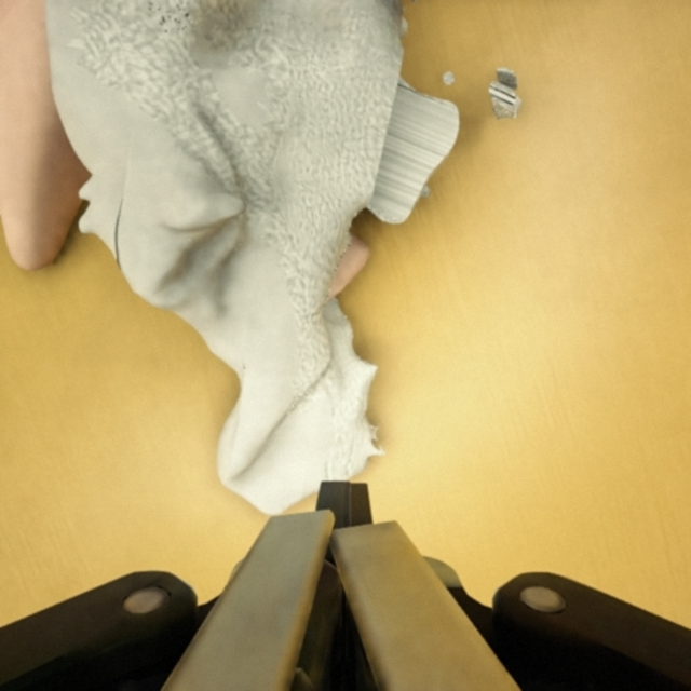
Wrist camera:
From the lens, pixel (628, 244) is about 0.298 m away.
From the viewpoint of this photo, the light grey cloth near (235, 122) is 0.194 m away.
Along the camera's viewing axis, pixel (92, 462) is 0.311 m out.
